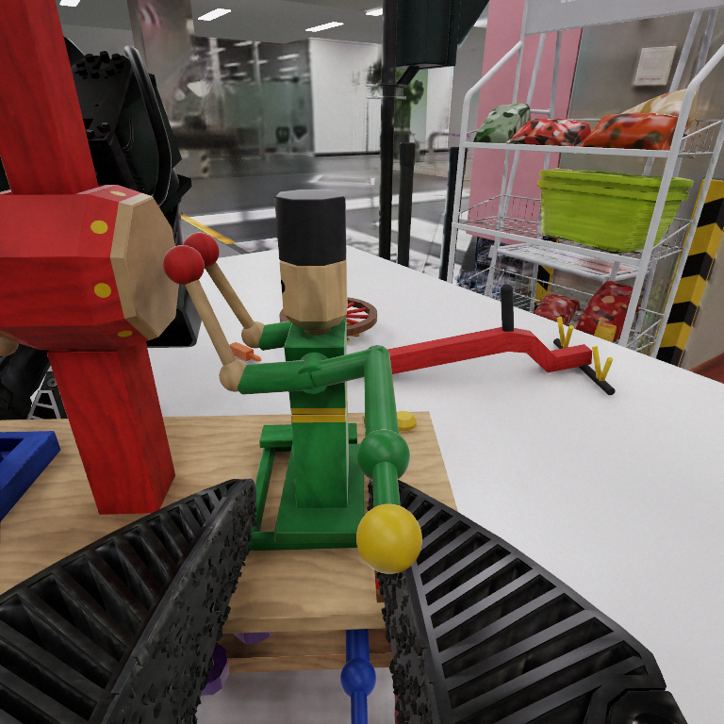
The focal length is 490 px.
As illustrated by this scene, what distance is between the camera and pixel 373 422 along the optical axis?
0.08 m

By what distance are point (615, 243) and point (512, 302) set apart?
120.0 centimetres

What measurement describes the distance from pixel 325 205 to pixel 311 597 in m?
0.09

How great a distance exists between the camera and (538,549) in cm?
26.0

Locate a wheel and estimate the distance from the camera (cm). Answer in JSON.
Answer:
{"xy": [370, 320], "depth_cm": 48.2}

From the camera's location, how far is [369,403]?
8.4 centimetres

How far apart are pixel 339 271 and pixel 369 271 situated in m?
0.63

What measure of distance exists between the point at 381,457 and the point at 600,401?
0.38 m

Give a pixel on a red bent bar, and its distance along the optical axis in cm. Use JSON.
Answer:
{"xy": [422, 356], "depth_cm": 41.7}

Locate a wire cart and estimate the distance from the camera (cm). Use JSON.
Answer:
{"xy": [555, 15], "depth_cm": 157.2}

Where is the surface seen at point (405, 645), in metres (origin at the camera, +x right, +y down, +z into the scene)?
(0.006, 0.039, 0.067)

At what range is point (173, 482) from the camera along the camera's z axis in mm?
145

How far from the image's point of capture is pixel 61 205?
96 mm

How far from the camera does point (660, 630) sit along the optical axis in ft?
0.72

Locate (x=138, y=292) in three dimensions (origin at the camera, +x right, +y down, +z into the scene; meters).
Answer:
(-0.046, -0.014, 0.101)

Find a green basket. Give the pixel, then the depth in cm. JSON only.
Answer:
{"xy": [583, 201], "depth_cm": 145.2}

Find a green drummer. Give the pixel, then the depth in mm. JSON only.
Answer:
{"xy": [309, 255], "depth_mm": 98}

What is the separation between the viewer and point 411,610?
0.06 m

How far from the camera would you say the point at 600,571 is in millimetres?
248

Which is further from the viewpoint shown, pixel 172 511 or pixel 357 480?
pixel 357 480

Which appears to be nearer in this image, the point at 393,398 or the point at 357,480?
the point at 393,398

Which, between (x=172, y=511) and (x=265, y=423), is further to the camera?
(x=265, y=423)
